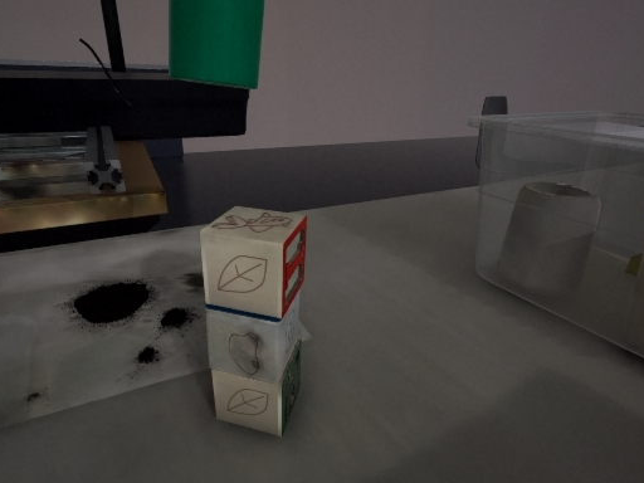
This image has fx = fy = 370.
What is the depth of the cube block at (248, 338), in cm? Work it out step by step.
True size ≈ 3.7 cm
Endpoints: (207, 341), (296, 335)
Size in pixels = √((296 − 207)² + (341 − 335)²) = 89 px
Depth = focal length × true size / size in pixels = 370 × 3.7 / 89 = 15.4 cm
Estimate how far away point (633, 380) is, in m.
0.193
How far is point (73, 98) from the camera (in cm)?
64.6
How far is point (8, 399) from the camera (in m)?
0.169
